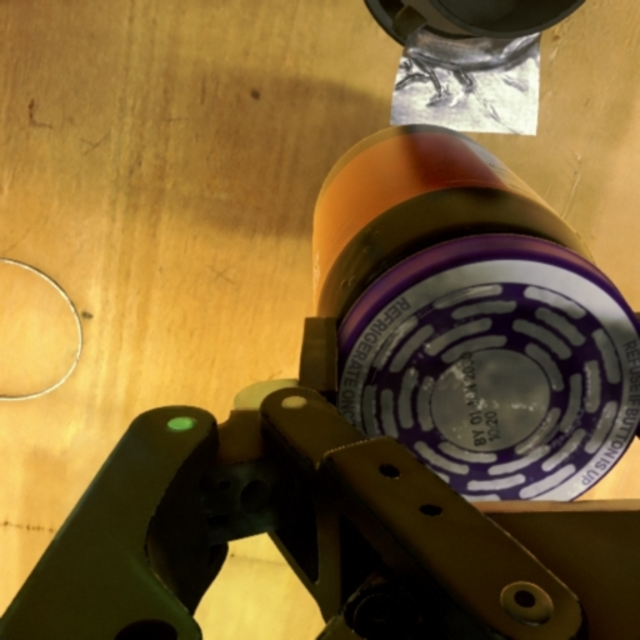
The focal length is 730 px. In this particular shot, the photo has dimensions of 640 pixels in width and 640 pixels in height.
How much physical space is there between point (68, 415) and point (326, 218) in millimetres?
253

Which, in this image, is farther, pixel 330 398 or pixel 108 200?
pixel 108 200

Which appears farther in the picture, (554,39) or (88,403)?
(88,403)

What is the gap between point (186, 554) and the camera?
10.3 centimetres

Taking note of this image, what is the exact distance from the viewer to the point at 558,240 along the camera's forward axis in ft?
0.507

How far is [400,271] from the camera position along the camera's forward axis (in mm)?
141

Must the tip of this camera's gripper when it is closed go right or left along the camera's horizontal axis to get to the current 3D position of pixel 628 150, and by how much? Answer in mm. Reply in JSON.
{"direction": "right", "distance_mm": 116}

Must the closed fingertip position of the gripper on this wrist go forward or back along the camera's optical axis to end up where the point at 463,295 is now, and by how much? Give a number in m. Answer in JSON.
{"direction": "back", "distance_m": 0.034}

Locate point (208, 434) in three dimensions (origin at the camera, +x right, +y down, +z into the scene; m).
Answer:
(-0.017, 0.018, 0.112)

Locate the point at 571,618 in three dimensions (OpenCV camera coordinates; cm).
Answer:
(2.5, 2.9, 7.2)

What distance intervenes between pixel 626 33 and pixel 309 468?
31.2 centimetres

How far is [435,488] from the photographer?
91 mm

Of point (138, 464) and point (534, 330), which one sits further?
point (534, 330)

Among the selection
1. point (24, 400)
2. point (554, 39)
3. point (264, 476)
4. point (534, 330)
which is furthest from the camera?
point (24, 400)

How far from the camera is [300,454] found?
4.20 inches

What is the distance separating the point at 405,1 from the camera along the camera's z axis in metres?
0.310

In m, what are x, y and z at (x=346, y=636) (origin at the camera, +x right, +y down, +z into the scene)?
(0.003, 0.035, 0.080)

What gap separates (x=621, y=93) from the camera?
0.345 meters

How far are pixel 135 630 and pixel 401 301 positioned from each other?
0.080 metres

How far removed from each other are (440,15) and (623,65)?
0.120m

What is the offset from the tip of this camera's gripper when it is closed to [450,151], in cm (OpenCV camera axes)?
(0.2, -5.1, 2.9)

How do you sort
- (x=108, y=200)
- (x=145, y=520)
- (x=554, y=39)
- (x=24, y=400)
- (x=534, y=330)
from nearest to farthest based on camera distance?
(x=145, y=520)
(x=534, y=330)
(x=554, y=39)
(x=108, y=200)
(x=24, y=400)

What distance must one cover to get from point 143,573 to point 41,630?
0.47 inches

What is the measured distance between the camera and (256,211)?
0.362 m

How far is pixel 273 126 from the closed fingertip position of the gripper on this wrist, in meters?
0.207

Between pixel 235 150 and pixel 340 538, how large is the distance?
27.8 cm

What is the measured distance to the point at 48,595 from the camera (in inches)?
3.20
